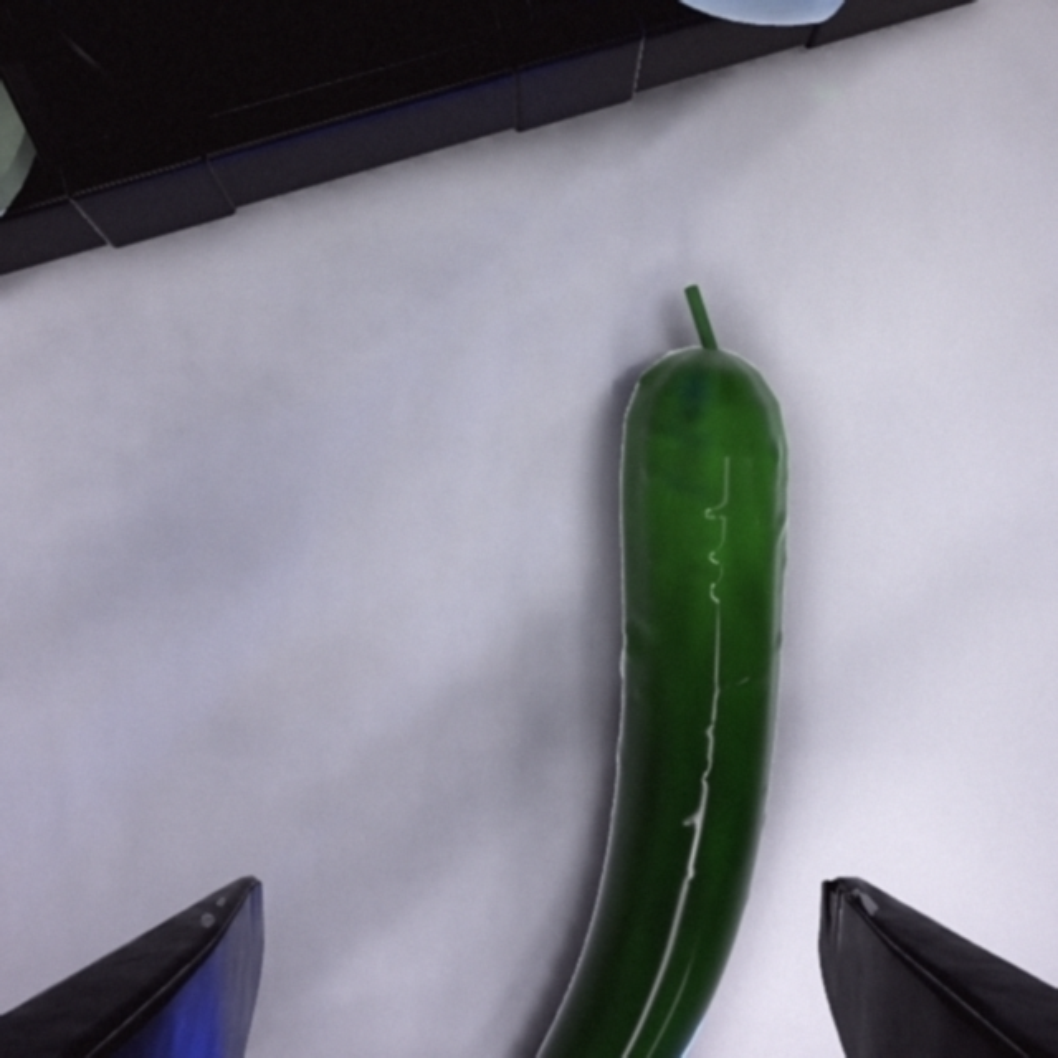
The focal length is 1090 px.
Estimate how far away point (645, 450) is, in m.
0.185
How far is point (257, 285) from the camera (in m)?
0.218
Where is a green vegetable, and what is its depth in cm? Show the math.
Location: (713, 490)
Opposite edges: (621, 671), (778, 693)
Size in the image = sqrt((778 - 621)^2 + (693 - 671)^2) = 159 px
True size ≈ 2.6 cm
Depth = focal length * true size / size in the image = 1090 * 2.6 / 159 = 17.8 cm
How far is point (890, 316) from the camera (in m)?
0.217
